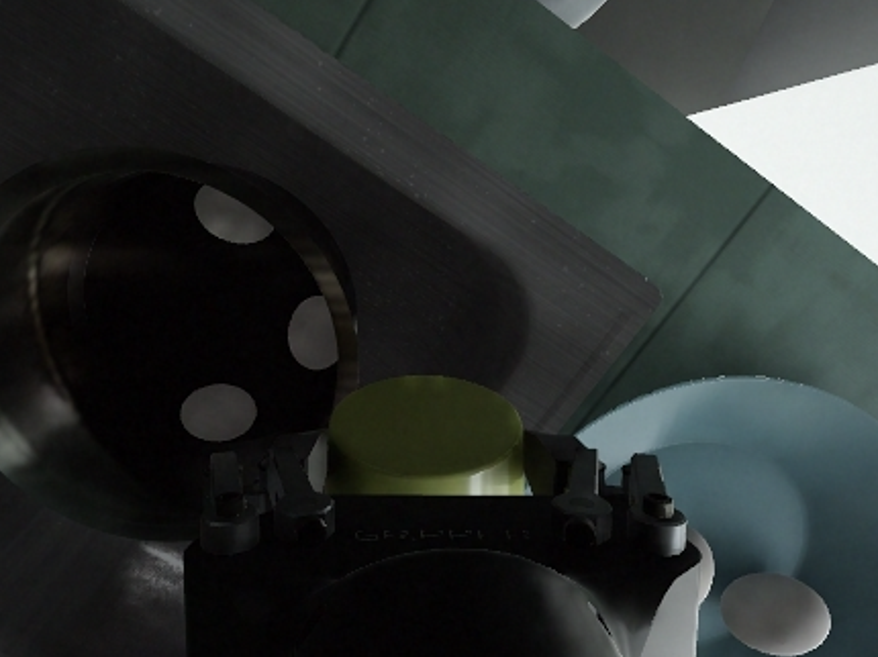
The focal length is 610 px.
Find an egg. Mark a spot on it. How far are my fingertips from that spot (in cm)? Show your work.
Where the fingertips would meet: pixel (424, 430), depth ≈ 22.7 cm
Egg: pixel (225, 411), depth ≈ 43.4 cm
Forward = object depth - fingertip depth = 43.4 - 22.7 = 20.7 cm
Right of the fingertips ≈ -14.1 cm
Down from the fingertips ≈ 2.1 cm
Straight-line distance = √(forward² + right² + down²) = √(20.7² + (-14.1)² + 2.1²) = 25.1 cm
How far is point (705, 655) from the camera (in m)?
0.370
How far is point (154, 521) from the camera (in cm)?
36.9
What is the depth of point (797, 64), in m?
1.100
